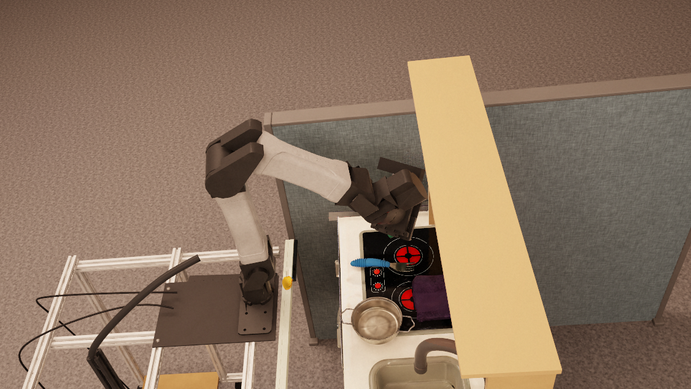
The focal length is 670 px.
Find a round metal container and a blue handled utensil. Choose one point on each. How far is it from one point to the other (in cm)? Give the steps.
Round metal container: at (380, 316), depth ≈ 134.6 cm
Blue handled utensil: at (369, 260), depth ≈ 143.3 cm
Gap in the image plane ≈ 10.0 cm
Depth gap = 143.3 - 134.6 = 8.7 cm
Total distance = sqrt(gap in the image plane^2 + depth gap^2) = sqrt(10.0^2 + 8.7^2) = 13.3 cm
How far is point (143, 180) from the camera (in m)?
2.72
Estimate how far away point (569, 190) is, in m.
1.60
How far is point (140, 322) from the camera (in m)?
2.21
